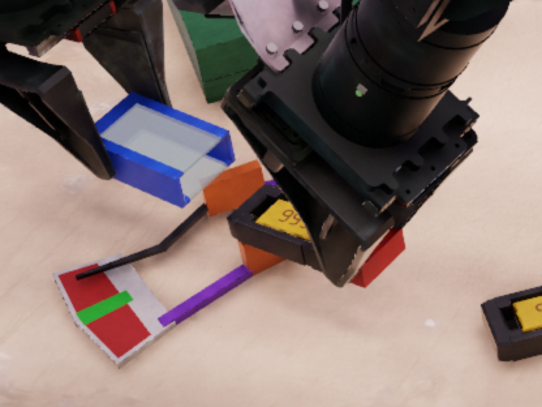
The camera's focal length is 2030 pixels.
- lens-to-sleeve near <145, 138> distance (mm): 1118
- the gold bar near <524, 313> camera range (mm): 1050
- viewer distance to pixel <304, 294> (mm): 1107
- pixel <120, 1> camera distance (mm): 1110
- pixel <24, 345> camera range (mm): 1113
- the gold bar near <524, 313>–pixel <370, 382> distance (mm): 87
